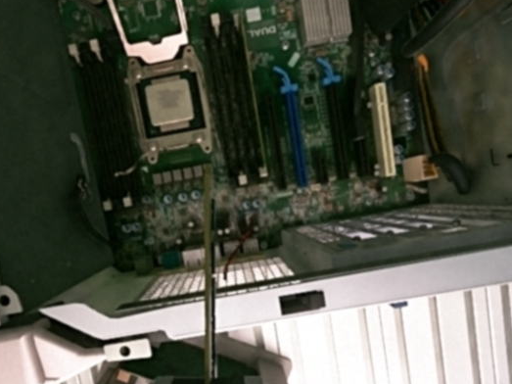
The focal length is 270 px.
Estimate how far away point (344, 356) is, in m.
0.309
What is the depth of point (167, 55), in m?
0.256
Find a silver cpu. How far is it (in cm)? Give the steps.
Location: (170, 98)
Edges: (164, 76), (175, 129)
Size in pixels = √((175 - 164)² + (129 - 76)²) = 54 px
True size ≈ 5.0 cm
Depth = focal length × true size / size in pixels = 270 × 5.0 / 54 = 25.0 cm
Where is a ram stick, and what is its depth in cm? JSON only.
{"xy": [208, 249], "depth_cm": 6.5}
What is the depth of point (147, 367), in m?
0.239
